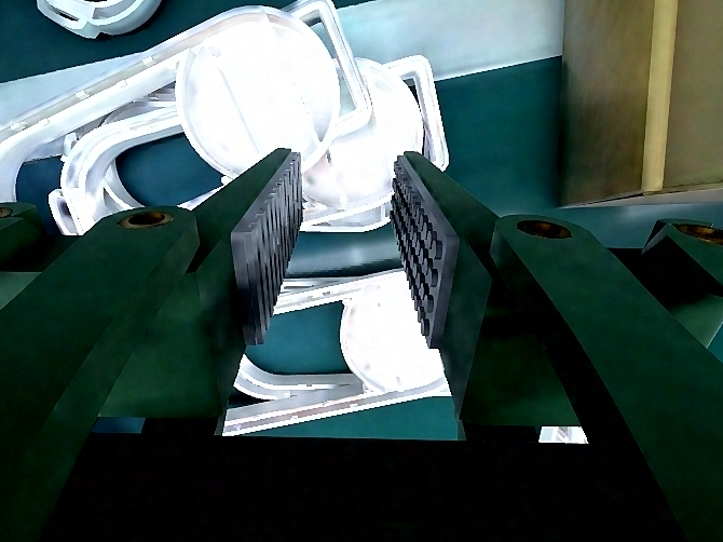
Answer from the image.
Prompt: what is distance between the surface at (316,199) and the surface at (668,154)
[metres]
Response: Looks like 0.138 m.

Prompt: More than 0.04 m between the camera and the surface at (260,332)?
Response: Yes

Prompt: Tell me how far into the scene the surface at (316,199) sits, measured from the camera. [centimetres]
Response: It's 17.0 cm away.

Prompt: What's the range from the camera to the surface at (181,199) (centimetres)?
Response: Depth: 18.9 cm.

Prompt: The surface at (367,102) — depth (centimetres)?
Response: Maybe 14.4 cm.

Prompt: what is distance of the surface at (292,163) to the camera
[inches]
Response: The depth is 4.0 in.

